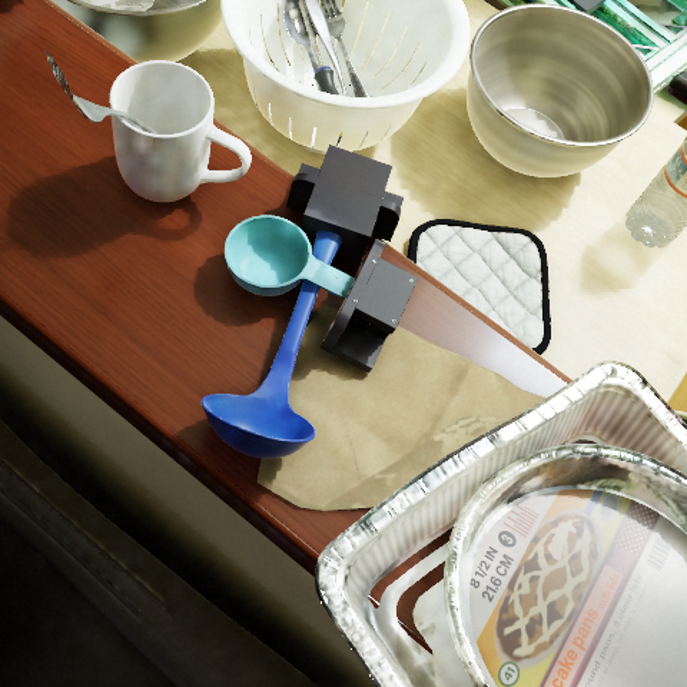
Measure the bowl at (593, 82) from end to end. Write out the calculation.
Physical size ~ 21.3 cm
Opposite edges: (466, 90), (653, 90)
Size in pixels = 653 - 466 = 187 px
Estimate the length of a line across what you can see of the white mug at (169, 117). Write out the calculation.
Physical size ~ 11.0 cm
Opposite edges: (150, 61), (194, 190)
Size in pixels = sqrt((194 - 150)**2 + (190 - 61)**2) = 136 px
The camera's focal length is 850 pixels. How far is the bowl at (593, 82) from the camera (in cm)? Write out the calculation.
Depth = focal length * physical size / size in pixels = 850 * 21.3 / 187 = 96.8 cm
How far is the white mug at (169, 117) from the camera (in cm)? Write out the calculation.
Depth = focal length * physical size / size in pixels = 850 * 11.0 / 136 = 68.8 cm
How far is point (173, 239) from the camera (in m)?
0.735
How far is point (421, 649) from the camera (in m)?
0.605
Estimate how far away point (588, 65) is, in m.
1.044
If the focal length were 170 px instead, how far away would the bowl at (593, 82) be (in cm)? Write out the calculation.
Depth = focal length * physical size / size in pixels = 170 * 21.3 / 187 = 19.4 cm
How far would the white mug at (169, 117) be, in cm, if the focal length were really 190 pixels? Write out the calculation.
Depth = focal length * physical size / size in pixels = 190 * 11.0 / 136 = 15.4 cm
